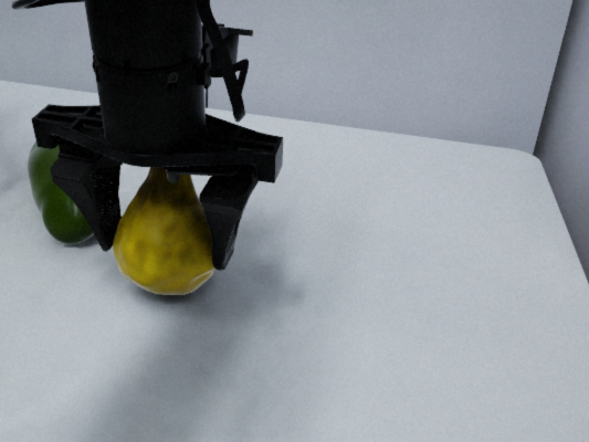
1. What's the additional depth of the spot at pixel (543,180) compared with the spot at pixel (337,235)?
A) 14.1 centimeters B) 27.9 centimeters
A
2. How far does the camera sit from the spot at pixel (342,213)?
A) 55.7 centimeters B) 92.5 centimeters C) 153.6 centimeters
A
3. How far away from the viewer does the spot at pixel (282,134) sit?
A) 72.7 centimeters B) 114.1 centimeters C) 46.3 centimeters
A
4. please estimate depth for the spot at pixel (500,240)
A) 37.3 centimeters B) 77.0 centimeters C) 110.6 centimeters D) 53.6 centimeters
D
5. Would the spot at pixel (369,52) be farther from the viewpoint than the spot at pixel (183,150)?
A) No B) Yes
B
